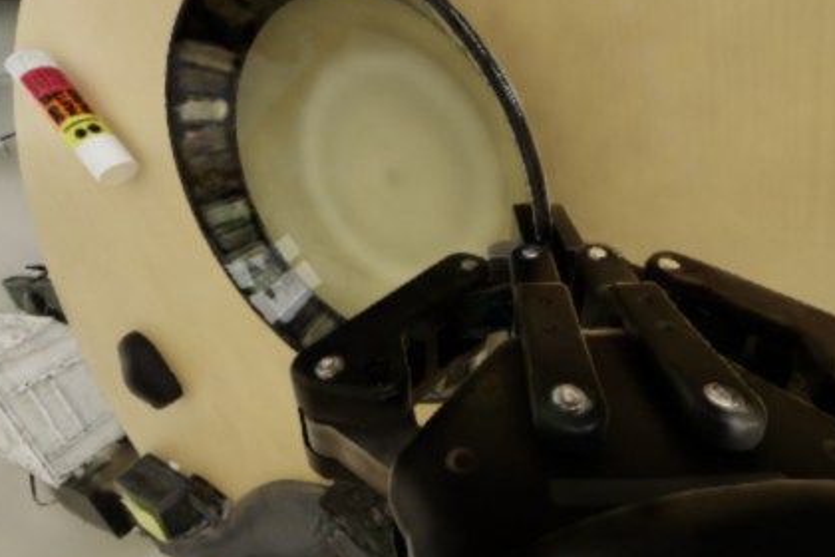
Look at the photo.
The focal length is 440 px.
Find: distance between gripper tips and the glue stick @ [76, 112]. 37.7 cm.
